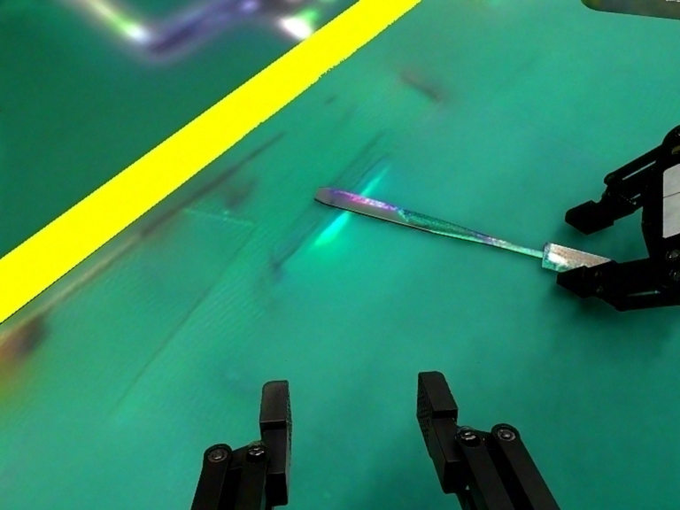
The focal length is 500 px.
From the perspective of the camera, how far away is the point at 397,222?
12.02 inches

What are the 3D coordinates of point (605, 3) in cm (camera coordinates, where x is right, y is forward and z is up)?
(7.7, 14.5, 7.3)

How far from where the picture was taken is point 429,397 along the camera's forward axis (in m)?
0.15

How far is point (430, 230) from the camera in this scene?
30.2 cm

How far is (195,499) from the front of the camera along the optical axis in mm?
118

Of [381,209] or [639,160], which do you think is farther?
[381,209]

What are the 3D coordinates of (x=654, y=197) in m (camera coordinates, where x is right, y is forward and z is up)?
(0.150, 0.236, 0.027)

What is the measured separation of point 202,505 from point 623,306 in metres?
0.22

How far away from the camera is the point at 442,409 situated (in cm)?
14.3

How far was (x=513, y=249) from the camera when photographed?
0.30 m

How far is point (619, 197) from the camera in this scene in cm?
26.7

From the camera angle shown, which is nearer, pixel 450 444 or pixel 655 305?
pixel 450 444

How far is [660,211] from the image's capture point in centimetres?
22.9

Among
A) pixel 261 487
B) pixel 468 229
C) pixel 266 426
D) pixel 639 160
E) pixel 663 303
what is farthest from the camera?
pixel 468 229

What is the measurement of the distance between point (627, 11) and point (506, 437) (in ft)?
0.42

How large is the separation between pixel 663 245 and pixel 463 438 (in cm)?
14.8

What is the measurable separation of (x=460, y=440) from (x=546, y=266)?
183 mm

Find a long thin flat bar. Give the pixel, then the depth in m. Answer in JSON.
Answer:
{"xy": [554, 256], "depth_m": 0.292}
